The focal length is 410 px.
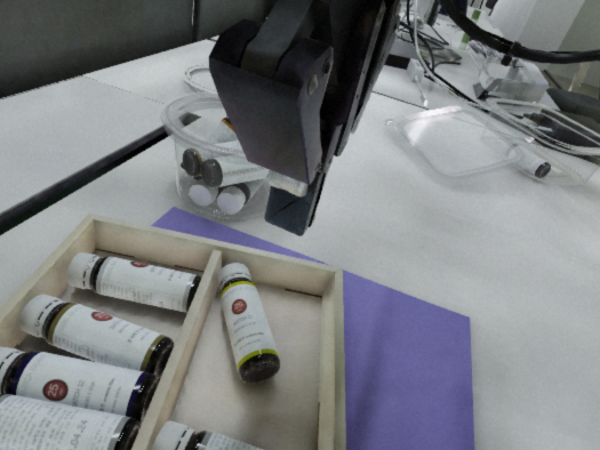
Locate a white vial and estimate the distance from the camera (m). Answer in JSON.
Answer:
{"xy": [154, 280], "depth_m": 0.249}

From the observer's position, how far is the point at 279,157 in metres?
0.138

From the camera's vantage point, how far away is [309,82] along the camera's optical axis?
0.338ft

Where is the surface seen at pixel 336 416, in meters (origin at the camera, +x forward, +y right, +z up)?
(0.200, 0.018, -0.094)

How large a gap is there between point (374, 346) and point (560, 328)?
0.174 m

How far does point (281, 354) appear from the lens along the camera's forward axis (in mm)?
253

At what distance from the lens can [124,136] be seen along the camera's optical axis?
16.96 inches

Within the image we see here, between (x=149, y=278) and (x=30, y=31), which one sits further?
(x=30, y=31)

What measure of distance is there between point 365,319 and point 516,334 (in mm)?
125

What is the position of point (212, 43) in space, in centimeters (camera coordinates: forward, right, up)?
(78.4, -16.9, 34.8)

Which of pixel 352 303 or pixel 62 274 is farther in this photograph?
pixel 352 303

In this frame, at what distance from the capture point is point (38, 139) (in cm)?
39.2

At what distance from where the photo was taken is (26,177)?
0.343 m

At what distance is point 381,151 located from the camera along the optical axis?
0.544 metres

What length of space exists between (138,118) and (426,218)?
0.343 metres

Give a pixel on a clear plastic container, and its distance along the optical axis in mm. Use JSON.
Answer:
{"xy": [471, 136], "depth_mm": 565}

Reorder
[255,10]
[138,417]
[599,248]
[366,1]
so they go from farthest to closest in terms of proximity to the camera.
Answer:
[255,10], [599,248], [138,417], [366,1]

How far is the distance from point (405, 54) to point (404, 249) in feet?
2.483

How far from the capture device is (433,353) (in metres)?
0.280
